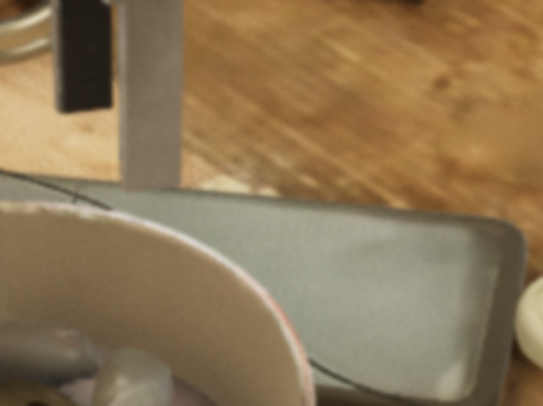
### Tell me the distance from the viewpoint to point 78,231. Roughly is fine. Spell it out.
Seventy-four centimetres.

### I'd like to know the distance between point 78,231 and point 457,370. Roughly is fine. Spell it out.
Eleven centimetres.

### How far does the camera sit from point 457,370? Roughly is fine. Spell it out.
Seventy-eight centimetres.

### From point 135,16, how far is point 405,224? Roughly is fine. Spell it out.
Nineteen centimetres.

### Which is closer to where the photo was taken from, point 135,16 or point 405,224?
Point 135,16.

### What's the range from the camera to point 90,298? Roughly is fine. Spell it out.
Seventy-five centimetres.

